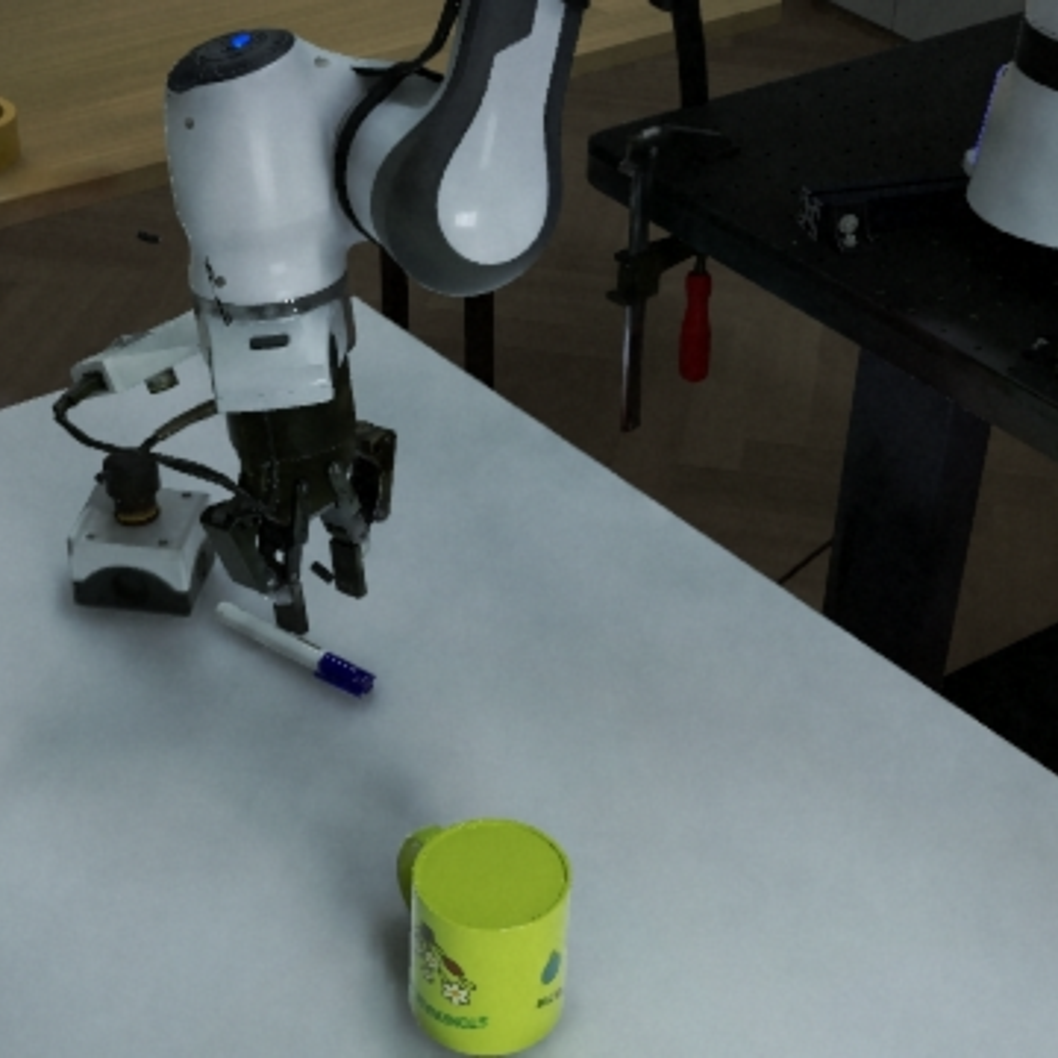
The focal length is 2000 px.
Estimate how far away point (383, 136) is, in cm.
105.5
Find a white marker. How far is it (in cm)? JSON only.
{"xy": [263, 630], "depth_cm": 133.9}
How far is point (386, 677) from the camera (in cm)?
132.9
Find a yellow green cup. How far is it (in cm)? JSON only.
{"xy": [480, 918], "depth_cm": 102.8}
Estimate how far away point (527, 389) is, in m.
3.049
